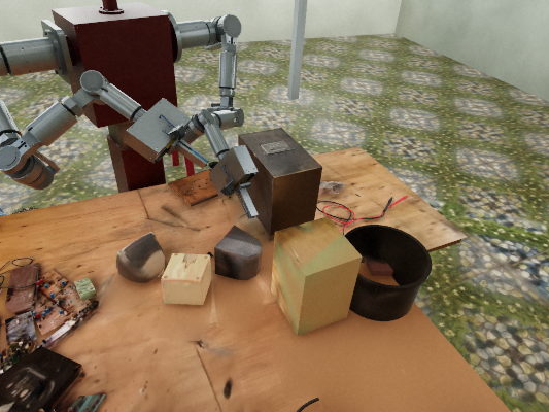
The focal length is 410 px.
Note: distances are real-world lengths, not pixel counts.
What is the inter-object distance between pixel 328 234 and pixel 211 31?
829mm

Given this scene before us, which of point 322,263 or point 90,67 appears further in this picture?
point 90,67

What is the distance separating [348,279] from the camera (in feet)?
3.017

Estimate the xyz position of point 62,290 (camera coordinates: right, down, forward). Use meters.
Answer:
(-0.528, 0.212, 1.038)

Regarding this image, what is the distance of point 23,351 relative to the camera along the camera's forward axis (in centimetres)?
89.1

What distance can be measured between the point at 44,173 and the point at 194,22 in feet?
2.211

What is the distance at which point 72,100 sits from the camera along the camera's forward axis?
94.8cm

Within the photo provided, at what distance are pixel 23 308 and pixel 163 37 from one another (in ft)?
2.666

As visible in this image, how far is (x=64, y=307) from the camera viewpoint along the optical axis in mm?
999

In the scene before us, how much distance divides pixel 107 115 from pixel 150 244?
43.4cm

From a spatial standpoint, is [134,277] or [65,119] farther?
[134,277]

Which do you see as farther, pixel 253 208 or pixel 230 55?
pixel 230 55

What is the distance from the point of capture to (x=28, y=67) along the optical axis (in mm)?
1071

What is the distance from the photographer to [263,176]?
1.144 metres

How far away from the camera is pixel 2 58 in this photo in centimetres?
103.0

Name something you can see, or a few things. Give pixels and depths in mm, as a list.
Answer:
- yellowish box [308,298]: 895 mm
- small dark grey speaker [240,248]: 1058 mm
- small green block [88,286]: 1030 mm

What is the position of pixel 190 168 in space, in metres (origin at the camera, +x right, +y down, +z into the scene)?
(-0.502, -0.224, 2.454)

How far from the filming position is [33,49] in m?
1.064
